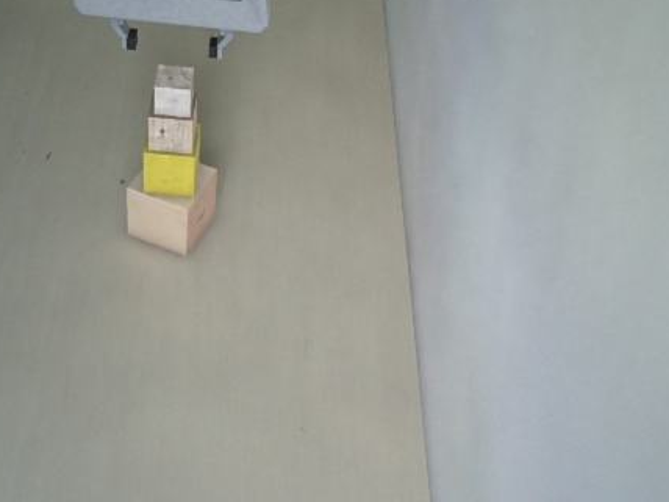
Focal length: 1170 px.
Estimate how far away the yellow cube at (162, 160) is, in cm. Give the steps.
Physical size ≈ 6.3 cm
Endpoints: (143, 160), (198, 160)
Apparent size = 198 - 143 = 55 px
Distance from the camera = focal length * physical size / apparent size = 1170 * 6.3 / 55 = 134.0 cm
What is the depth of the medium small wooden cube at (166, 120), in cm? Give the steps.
Physical size ≈ 5.3 cm
Endpoints: (148, 119), (196, 123)
Apparent size = sqrt((196 - 148)^2 + (123 - 119)^2) = 48 px
Distance from the camera = focal length * physical size / apparent size = 1170 * 5.3 / 48 = 129.2 cm
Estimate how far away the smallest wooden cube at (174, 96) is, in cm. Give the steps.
Physical size ≈ 5.5 cm
Endpoints: (174, 66), (174, 115)
Apparent size = 115 - 66 = 49 px
Distance from the camera = focal length * physical size / apparent size = 1170 * 5.5 / 49 = 131.3 cm
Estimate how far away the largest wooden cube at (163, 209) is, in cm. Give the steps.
Physical size ≈ 11.2 cm
Endpoints: (127, 209), (215, 209)
Apparent size = 215 - 127 = 88 px
Distance from the camera = focal length * physical size / apparent size = 1170 * 11.2 / 88 = 148.9 cm
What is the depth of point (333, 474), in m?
1.24
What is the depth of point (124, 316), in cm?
134.9
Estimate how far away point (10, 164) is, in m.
1.50
